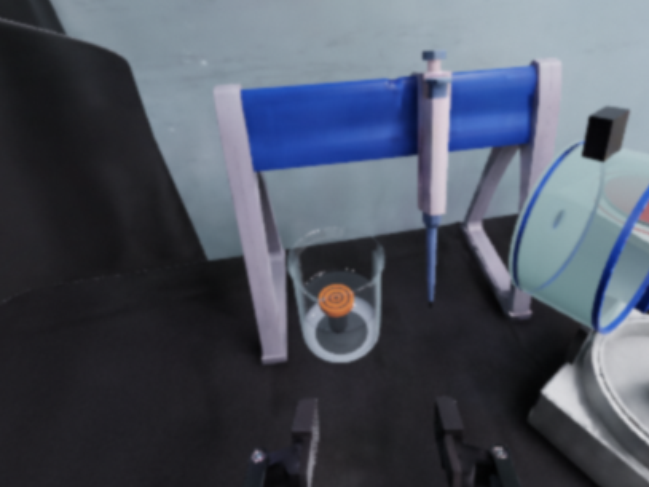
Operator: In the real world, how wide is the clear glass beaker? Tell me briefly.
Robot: Maybe 8.3 cm.
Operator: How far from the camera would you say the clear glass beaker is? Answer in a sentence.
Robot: I'd estimate 44.0 cm.
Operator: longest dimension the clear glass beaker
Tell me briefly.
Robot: Estimated 13.9 cm.
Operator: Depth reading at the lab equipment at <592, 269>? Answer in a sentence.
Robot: I'd estimate 26.5 cm.
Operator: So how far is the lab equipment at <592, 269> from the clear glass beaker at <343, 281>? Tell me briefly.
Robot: Estimated: 24.8 cm.
